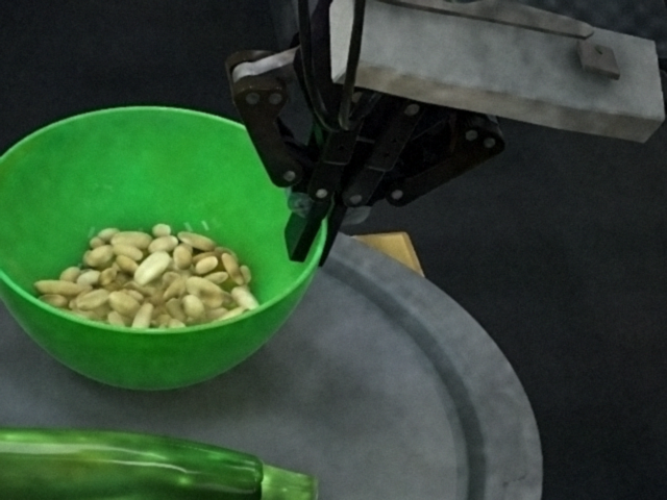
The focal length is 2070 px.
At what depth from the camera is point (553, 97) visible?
2.582 feet

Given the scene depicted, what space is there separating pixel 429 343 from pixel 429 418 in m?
0.046

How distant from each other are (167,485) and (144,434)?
28 mm

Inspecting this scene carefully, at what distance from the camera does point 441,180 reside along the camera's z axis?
92.3 centimetres

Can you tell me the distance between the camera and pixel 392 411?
95.1cm

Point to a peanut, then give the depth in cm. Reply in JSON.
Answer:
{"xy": [156, 269], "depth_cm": 96.3}

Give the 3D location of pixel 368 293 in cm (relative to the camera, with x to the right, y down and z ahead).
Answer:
(1.7, 2.1, 100.8)

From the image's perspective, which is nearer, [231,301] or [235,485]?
[235,485]

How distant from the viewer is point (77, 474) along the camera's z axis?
861mm

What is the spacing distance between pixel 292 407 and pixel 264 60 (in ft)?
0.545

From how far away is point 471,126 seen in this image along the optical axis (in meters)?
0.905

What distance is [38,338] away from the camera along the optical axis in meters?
0.902

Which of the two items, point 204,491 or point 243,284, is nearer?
point 204,491

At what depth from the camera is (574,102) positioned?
790mm

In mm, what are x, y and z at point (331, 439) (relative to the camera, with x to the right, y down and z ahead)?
(-1, 85, 935)

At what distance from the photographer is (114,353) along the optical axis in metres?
0.880

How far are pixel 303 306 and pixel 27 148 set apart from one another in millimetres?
153

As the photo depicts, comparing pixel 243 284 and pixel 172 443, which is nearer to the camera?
pixel 172 443
